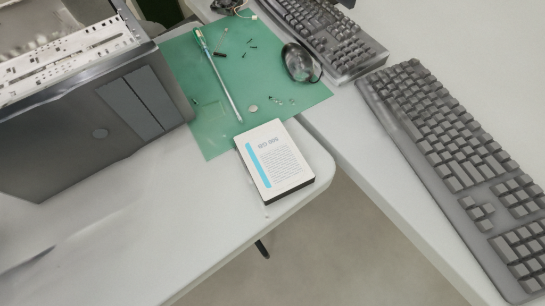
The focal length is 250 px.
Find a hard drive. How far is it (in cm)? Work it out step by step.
Position in the image: (265, 161)
Opposite edges: (248, 172), (297, 147)
Apparent size = √((297 − 248)² + (172 − 147)²) = 55 px
Physical size ≈ 10.0 cm
Depth = focal length × physical size / apparent size = 250 × 10.0 / 55 = 45.5 cm
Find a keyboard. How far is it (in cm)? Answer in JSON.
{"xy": [489, 219], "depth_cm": 38.6}
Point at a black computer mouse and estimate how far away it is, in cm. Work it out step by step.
Position in the image: (299, 70)
Opposite edges: (287, 73), (310, 56)
Apparent size = √((310 − 287)² + (73 − 56)²) = 29 px
Physical size ≈ 6.7 cm
Depth = focal length × physical size / apparent size = 250 × 6.7 / 29 = 57.8 cm
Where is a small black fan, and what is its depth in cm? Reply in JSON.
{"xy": [219, 9], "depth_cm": 70.8}
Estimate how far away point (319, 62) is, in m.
0.578
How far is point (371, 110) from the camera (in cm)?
51.8
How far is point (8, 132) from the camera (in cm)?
35.1
